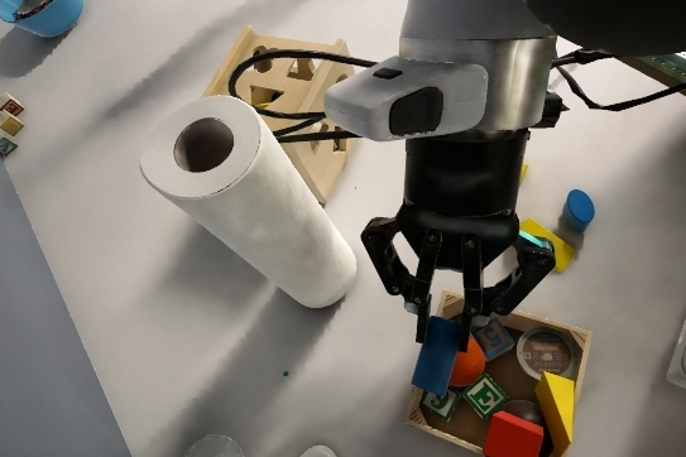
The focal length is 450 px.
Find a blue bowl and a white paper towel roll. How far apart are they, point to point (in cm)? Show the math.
Blue bowl: at (53, 27), depth ≈ 88.2 cm
White paper towel roll: at (269, 219), depth ≈ 33.1 cm
Gap in the image plane ≈ 64.4 cm
Depth gap = 88.2 − 33.1 = 55.1 cm
Total distance = √(gap in the image plane² + depth gap²) = √(64.4² + 55.1²) = 84.8 cm
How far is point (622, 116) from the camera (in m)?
0.518
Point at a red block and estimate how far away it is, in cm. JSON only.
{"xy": [503, 434], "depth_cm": 36.2}
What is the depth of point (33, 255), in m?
0.665
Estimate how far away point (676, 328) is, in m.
0.425
